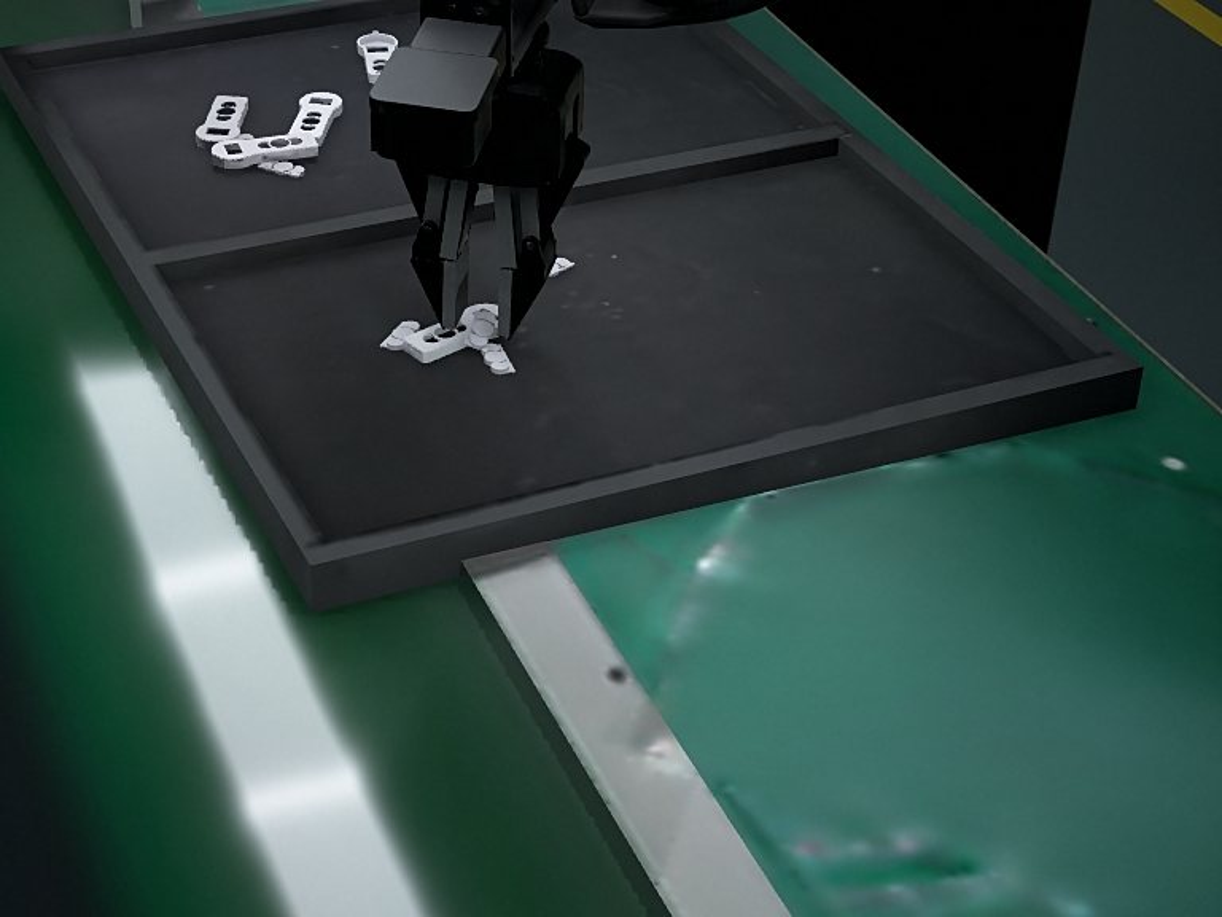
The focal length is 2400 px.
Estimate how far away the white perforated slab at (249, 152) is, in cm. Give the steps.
Actual span ≈ 5.9 cm
Endpoints: (211, 156), (318, 145)
Span in the image = sqrt((318 - 211)^2 + (156 - 145)^2) = 108 px
Depth = focal length * actual span / span in the image = 2400 * 5.9 / 108 = 131.1 cm
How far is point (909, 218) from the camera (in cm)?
130.3
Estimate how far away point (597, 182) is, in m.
1.302
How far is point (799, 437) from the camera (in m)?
1.099
